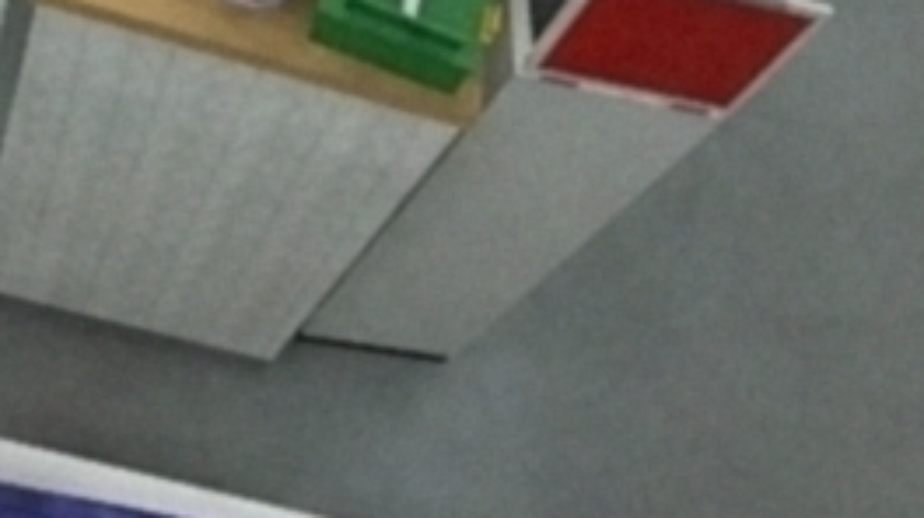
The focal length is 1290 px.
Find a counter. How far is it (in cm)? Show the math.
Position in the image: (141, 106)
Endpoints: (28, 36), (450, 142)
Apparent size = √((450 - 28)² + (142 - 36)²) = 435 px
True size ≈ 54.3 cm
Depth = focal length × true size / apparent size = 1290 × 54.3 / 435 = 161.0 cm
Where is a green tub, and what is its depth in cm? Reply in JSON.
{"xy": [411, 33], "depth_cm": 153.2}
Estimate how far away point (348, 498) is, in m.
2.30
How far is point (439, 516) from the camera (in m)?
2.33
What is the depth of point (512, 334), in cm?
256.0
